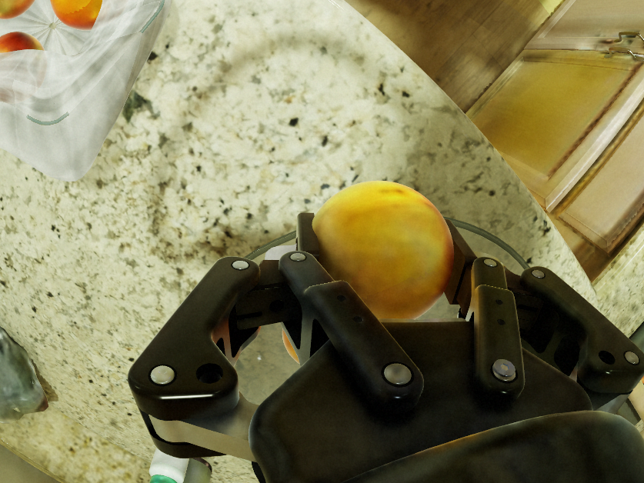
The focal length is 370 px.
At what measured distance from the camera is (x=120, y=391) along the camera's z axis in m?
0.407

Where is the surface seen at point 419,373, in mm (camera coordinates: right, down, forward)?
(20, 27, 71)

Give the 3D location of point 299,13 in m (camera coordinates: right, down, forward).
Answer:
(-0.015, -0.170, 0.243)

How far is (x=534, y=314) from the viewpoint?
0.119 meters

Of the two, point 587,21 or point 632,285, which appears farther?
point 587,21

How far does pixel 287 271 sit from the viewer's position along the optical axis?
0.368 ft

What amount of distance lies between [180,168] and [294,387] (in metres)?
0.259

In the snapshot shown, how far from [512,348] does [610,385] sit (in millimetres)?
37

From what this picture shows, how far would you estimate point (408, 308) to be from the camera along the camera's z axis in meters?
0.131

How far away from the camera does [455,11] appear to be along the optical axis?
3.296 feet

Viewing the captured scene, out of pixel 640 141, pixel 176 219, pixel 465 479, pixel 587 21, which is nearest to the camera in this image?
pixel 465 479

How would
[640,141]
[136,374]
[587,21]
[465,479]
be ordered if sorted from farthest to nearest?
[587,21], [640,141], [136,374], [465,479]

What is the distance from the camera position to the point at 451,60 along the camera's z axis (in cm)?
107.7

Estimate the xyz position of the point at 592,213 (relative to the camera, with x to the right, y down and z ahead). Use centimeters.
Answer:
(41.6, -4.2, 47.1)

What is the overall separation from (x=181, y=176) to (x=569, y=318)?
28.7 centimetres

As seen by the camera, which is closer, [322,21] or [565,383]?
[565,383]

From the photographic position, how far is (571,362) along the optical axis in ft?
0.343

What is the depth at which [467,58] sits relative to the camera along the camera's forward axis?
1.074 m

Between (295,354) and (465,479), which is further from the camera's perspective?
(295,354)

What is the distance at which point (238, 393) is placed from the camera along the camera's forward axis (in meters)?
0.075

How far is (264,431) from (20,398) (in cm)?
50.3

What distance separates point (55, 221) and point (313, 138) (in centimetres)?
26.3

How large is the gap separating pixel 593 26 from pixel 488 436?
3.705 ft
